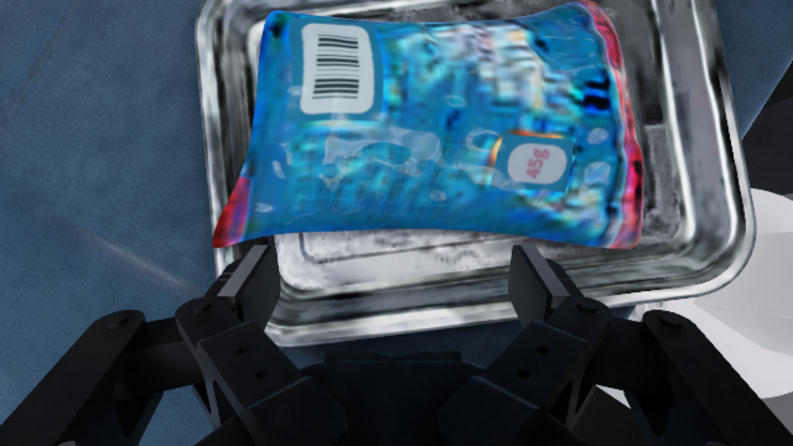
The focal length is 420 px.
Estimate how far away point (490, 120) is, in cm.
18.2
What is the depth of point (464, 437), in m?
0.065
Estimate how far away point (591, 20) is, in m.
0.199
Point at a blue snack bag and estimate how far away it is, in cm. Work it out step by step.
Position in the image: (467, 128)
Edges: (252, 123), (634, 124)
Apparent size = √((634 − 252)² + (124 − 123)²) = 382 px
Actual size ≈ 17.1 cm
Depth = focal length × actual size ÷ apparent size = 420 × 17.1 ÷ 382 = 18.8 cm
